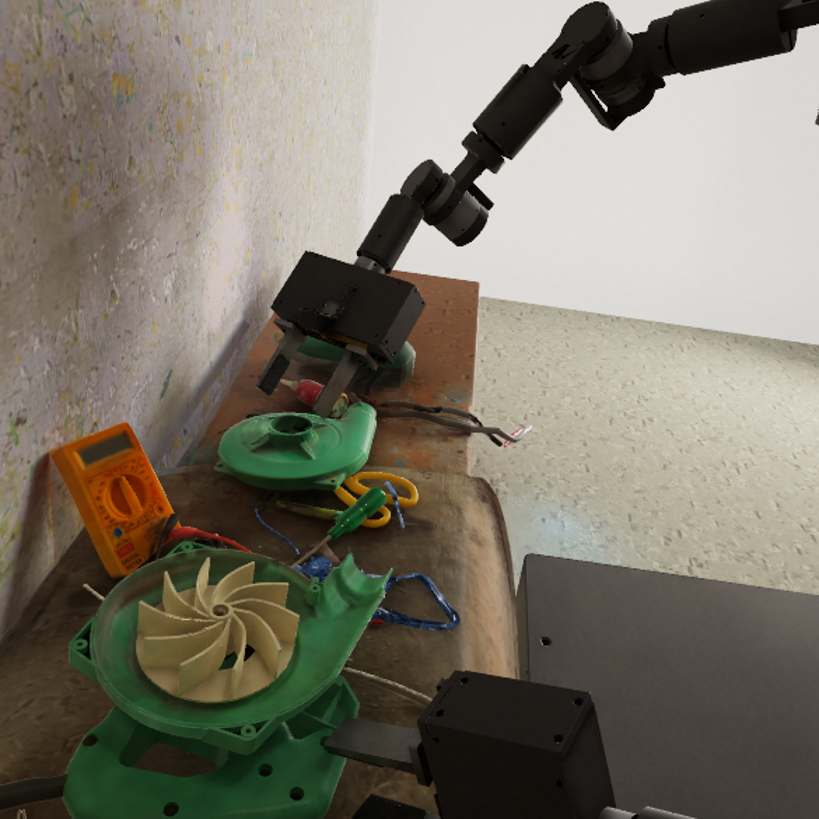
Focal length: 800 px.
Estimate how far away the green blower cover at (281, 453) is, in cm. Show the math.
Real size ≈ 17.7 cm
Edge pixels: (214, 461), (372, 443)
Size in pixels = sqrt((372 - 214)^2 + (461 - 443)^2) = 159 px
Distance from the camera = focal length * real size / size in pixels = 800 * 17.7 / 159 = 89.1 cm
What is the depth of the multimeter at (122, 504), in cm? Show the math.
Real size ≈ 12.1 cm
Edge pixels: (88, 435), (149, 557)
Size in pixels = sqrt((149 - 88)^2 + (557 - 435)^2) = 136 px
Distance from the camera = focal length * real size / size in pixels = 800 * 12.1 / 136 = 71.2 cm
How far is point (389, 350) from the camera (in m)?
0.874
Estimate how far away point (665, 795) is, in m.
0.724
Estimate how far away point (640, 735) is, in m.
0.779
